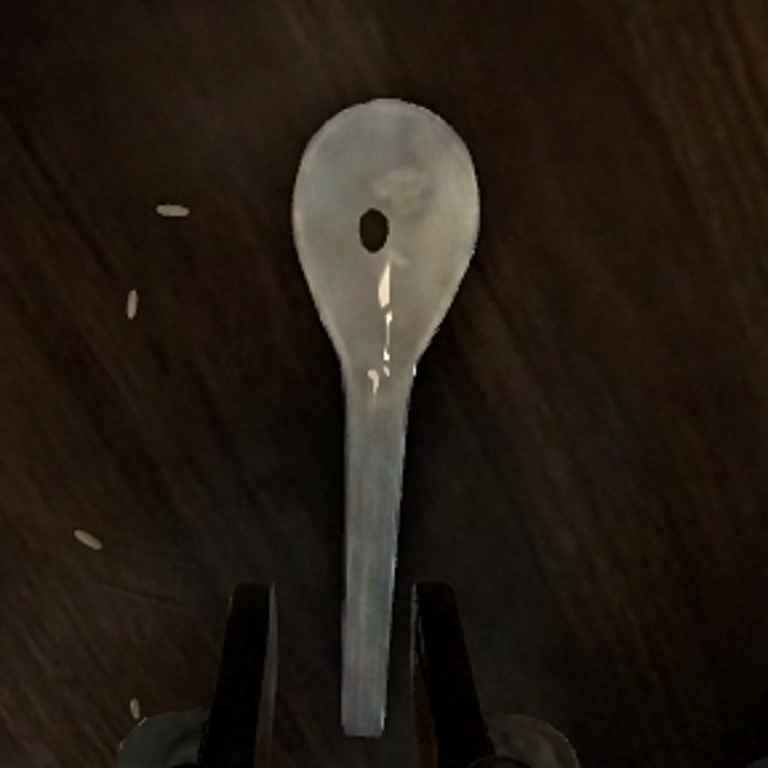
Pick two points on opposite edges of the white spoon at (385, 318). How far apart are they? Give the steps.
True span ≈ 13.7 cm
Endpoints: (385, 99), (385, 703)
Span in the image = 703 − 99 = 604 px
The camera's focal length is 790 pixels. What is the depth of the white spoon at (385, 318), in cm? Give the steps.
Distance = focal length × true span ÷ span in the image = 790 × 13.7 ÷ 604 = 17.9 cm
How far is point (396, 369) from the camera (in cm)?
16.5
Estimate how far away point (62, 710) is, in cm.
19.7
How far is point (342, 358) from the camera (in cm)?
16.4
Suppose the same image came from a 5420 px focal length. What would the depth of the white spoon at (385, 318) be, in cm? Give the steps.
Distance = focal length × true span ÷ span in the image = 5420 × 13.7 ÷ 604 = 122.9 cm
